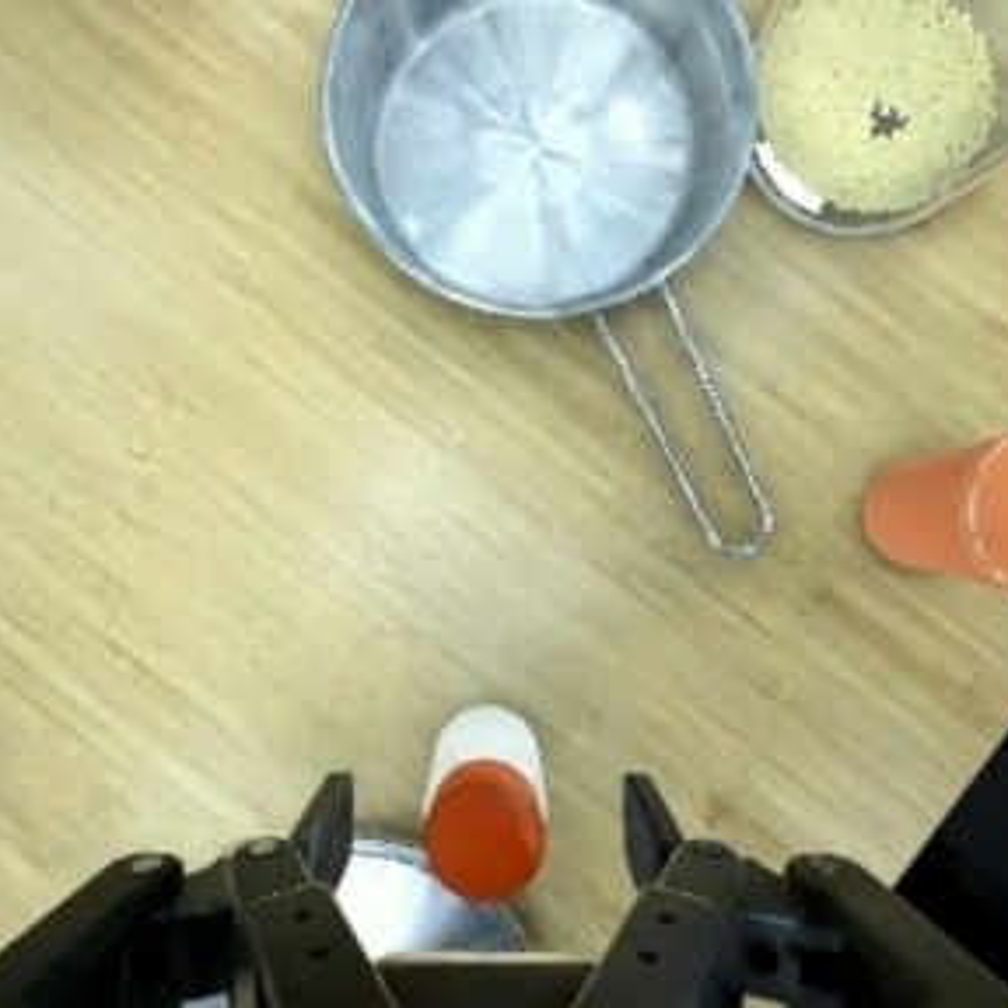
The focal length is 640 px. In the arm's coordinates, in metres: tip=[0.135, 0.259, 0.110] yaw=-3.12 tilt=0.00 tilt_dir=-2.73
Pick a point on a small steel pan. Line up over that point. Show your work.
Small steel pan: pixel (663, 117)
Spot straight below the gripper: (490, 758)
Gap right in the image ≈ 0.055 m
Gap up in the image ≈ 0.202 m
Image right, in the arm's axes = (cos(yaw), sin(yaw)) = (cos(-3.12), sin(-3.12)) = (-1.000, -0.022)
Image up, in the arm's axes = (-sin(yaw), cos(yaw)) = (0.022, -1.000)
Move = gap right × image right + gap up × image up = 0.055 × (-1.000, -0.022) + 0.202 × (0.022, -1.000) = (-0.051, -0.203) m
Goal = tip + move = (0.135, 0.259) + (-0.051, -0.203) = (0.084, 0.056) m
Distance to move = √((-0.051)² + (-0.203)²) = 0.209 m
Lined up to begin with (within 0.02 m)? 0.209 ≥ 0.02, so no
